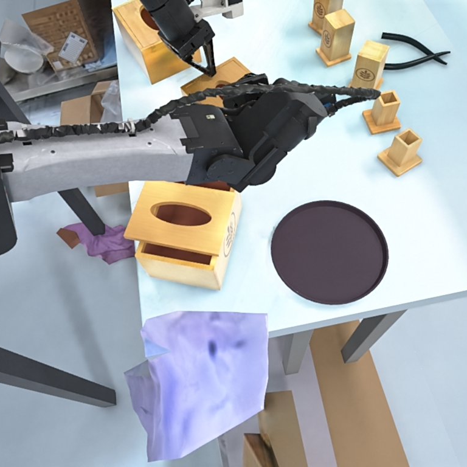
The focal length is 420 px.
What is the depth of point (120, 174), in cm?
43.1
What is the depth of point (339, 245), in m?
0.668
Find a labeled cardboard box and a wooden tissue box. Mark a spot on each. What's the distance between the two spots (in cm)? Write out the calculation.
Labeled cardboard box: pixel (73, 49), depth ≈ 175.2 cm
Wooden tissue box: pixel (160, 56), depth ≈ 83.5 cm
Difference in the image plane ≈ 64.2 cm
Depth difference = 175.2 − 83.5 = 91.7 cm
Total distance = √(difference in the image plane² + depth difference²) = √(64.2² + 91.7²) = 111.9 cm
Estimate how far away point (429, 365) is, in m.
1.290
